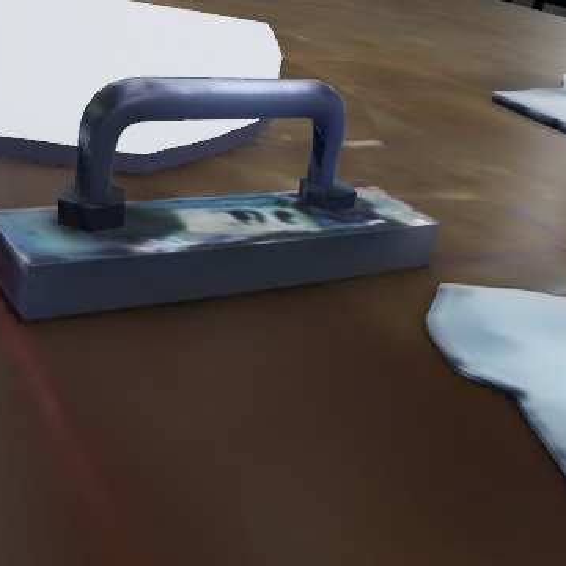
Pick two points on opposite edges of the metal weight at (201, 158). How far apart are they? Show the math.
Physical size ≈ 8.4 cm
Opposite edges: (191, 77), (219, 295)
Size in pixels = √((219 - 191)² + (295 - 77)²) = 220 px
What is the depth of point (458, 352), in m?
0.309
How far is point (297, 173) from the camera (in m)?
0.486
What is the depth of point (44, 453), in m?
0.223
